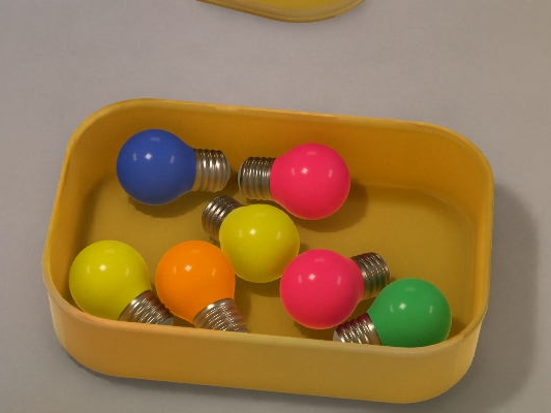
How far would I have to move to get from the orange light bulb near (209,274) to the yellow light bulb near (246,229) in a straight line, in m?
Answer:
Roughly 0.04 metres
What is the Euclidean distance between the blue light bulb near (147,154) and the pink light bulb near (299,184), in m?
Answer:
Roughly 0.09 metres
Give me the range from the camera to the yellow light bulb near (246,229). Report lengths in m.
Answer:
Roughly 1.19 metres
